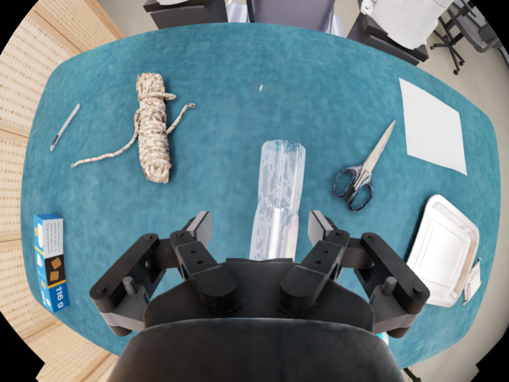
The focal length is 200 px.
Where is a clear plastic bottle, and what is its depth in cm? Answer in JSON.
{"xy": [270, 235], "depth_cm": 20.9}
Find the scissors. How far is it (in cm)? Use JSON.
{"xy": [368, 183], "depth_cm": 25.5}
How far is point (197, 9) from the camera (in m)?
0.291
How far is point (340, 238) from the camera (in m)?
0.099
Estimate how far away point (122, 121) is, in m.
0.273
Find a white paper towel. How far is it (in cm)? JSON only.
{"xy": [436, 136], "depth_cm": 26.3}
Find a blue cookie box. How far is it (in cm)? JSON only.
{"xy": [50, 279], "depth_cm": 21.7}
